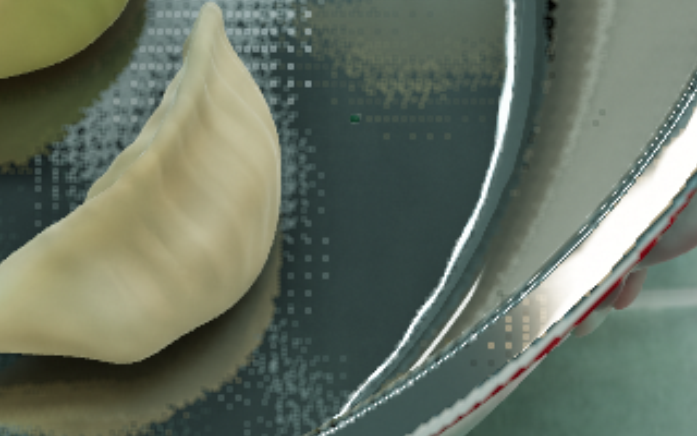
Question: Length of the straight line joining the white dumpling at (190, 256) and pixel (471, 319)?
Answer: Around 1.5 in

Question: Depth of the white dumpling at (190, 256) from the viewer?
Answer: Around 30.5 in

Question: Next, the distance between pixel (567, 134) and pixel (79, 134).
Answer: Around 2.6 in

